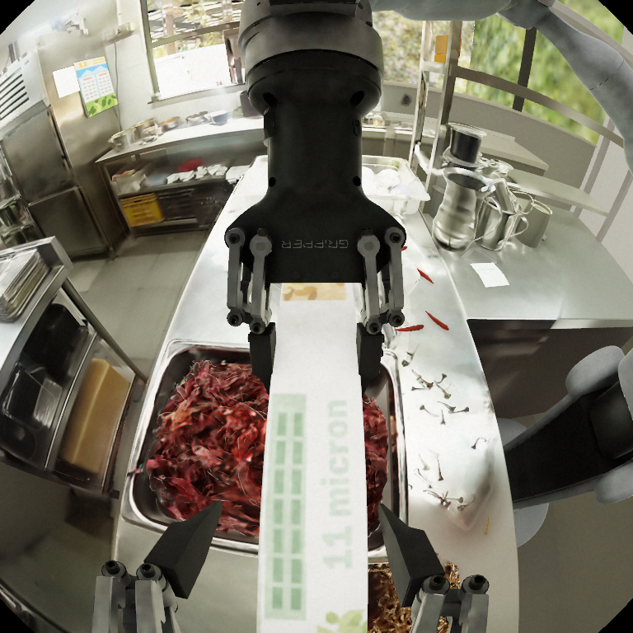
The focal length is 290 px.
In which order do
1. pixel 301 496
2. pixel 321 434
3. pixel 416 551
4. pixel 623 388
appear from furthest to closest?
pixel 623 388, pixel 321 434, pixel 301 496, pixel 416 551

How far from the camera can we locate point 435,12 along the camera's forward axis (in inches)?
5.08

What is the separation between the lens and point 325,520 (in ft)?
0.389

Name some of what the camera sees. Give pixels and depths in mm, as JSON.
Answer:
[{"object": "steel pot", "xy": [463, 190], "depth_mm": 551}]

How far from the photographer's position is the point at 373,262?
138 millimetres

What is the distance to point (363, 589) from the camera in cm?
9.4

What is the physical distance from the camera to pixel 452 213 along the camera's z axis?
61.7 cm

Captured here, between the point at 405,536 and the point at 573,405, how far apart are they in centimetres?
53.8

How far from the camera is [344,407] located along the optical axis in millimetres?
157

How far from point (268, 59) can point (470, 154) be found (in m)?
0.734

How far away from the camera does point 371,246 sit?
0.135m

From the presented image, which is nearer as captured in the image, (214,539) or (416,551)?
(416,551)

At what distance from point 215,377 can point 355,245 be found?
0.948 ft

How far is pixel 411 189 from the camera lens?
0.859 meters

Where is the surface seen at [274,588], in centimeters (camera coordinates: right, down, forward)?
(-2.0, 12.9, 9.5)

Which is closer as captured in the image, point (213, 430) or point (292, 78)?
point (292, 78)

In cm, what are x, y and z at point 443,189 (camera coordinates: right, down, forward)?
(35.6, -35.6, 71.7)

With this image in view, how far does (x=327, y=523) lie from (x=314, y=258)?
0.435ft
